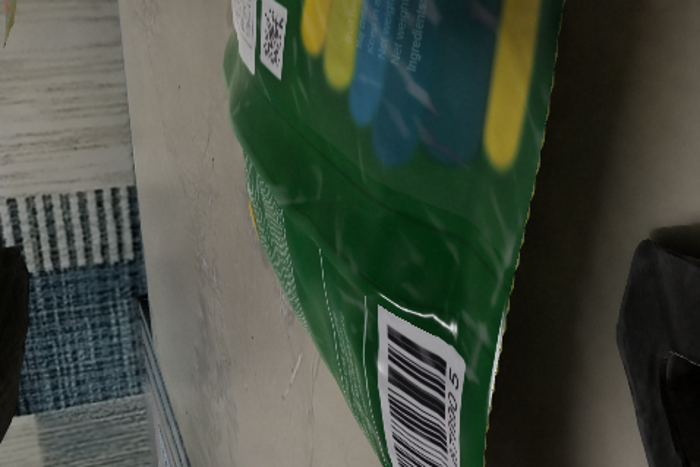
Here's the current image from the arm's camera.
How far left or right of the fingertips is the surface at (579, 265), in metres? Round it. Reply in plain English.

The off-center distance of the surface at (579, 265) from the gripper centerline is 0.04 metres to the right.

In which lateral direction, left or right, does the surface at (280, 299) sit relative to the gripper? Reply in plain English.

Horizontally, the surface at (280, 299) is offset from the gripper to the left.

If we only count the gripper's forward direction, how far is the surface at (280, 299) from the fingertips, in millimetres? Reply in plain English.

Looking down the gripper's axis, the fingertips are behind the surface at (280, 299) by 148 millimetres.

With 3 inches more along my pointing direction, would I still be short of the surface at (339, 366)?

No

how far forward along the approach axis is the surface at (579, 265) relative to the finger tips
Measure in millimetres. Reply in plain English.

Looking down the gripper's axis, the fingertips are behind the surface at (579, 265) by 14 millimetres.

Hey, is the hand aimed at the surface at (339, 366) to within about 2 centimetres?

No

